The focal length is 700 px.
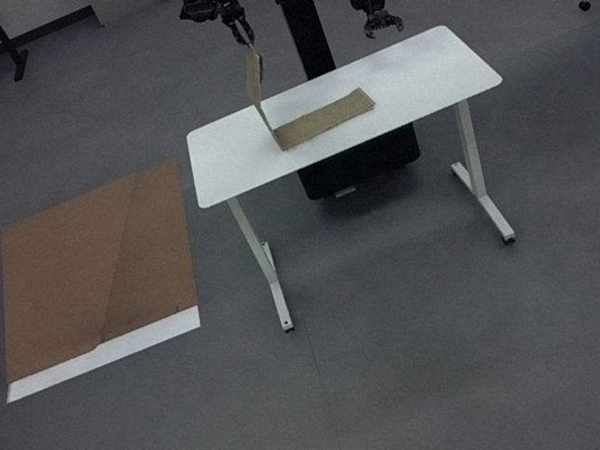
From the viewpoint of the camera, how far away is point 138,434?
288.6 centimetres

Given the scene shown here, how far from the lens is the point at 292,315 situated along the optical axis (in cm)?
310.7

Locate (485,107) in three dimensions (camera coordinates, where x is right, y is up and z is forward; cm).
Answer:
(99.9, 63.5, 378.3)

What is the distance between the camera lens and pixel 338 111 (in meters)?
2.713

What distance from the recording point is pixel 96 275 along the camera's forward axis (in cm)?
377.5

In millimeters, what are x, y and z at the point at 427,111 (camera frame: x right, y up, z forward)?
(462, 411, 2526)

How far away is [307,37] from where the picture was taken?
3338 mm

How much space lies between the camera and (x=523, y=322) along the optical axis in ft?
8.855

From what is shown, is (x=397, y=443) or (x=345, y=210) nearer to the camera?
(x=397, y=443)

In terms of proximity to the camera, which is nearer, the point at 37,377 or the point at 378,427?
the point at 378,427

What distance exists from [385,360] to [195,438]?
2.702ft

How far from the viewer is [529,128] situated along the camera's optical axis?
3.535 meters

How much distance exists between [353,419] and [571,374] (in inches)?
31.25

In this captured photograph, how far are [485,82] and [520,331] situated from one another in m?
0.946

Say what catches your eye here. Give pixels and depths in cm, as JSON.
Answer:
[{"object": "brown towel", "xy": [343, 110], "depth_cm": 270.8}]

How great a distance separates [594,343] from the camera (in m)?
2.540

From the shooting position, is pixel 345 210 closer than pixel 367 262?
No

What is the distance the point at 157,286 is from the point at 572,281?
6.450 feet
